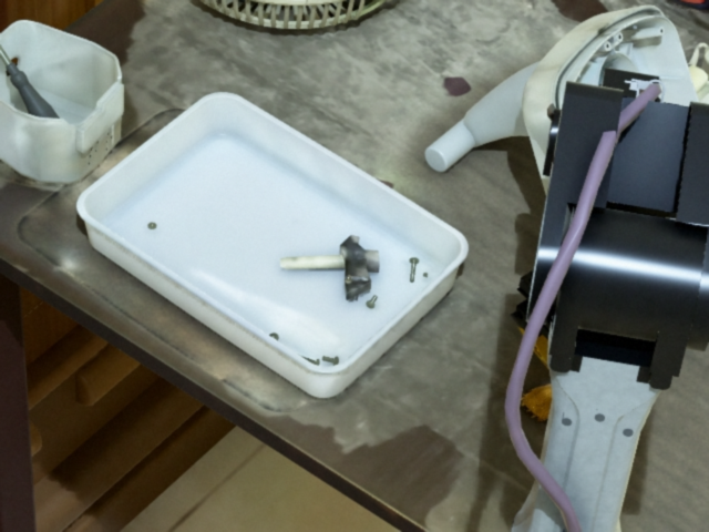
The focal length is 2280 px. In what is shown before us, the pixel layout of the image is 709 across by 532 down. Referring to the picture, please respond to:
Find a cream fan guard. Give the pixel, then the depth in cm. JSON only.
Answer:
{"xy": [311, 3], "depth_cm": 174.2}

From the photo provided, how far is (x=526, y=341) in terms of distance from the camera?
1117 mm

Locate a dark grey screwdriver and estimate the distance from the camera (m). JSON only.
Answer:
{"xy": [30, 98], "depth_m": 1.669}

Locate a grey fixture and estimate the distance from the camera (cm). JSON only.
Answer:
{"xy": [355, 285], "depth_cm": 161.0}

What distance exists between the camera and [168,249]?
1.641m

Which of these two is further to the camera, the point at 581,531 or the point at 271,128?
the point at 271,128

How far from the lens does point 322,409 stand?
155.5cm

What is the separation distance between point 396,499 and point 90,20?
0.513m

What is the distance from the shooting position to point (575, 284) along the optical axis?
1.117 metres

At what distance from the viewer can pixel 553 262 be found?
3.662ft

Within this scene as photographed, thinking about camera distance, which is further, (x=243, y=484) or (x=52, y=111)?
(x=243, y=484)

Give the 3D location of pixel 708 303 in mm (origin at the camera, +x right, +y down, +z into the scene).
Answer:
(172, 18, 1112)

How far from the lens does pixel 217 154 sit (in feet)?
5.605

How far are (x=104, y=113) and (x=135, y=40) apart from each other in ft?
0.510

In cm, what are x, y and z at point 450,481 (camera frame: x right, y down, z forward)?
(6.4, 14.3, 152.1)

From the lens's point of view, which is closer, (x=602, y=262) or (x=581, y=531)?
(x=602, y=262)

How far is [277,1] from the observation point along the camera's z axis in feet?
5.705

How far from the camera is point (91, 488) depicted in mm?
2376

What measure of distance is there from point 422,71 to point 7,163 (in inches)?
13.21

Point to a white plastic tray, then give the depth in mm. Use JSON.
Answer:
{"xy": [221, 180], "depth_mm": 1691}

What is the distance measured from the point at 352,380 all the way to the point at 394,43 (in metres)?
0.351
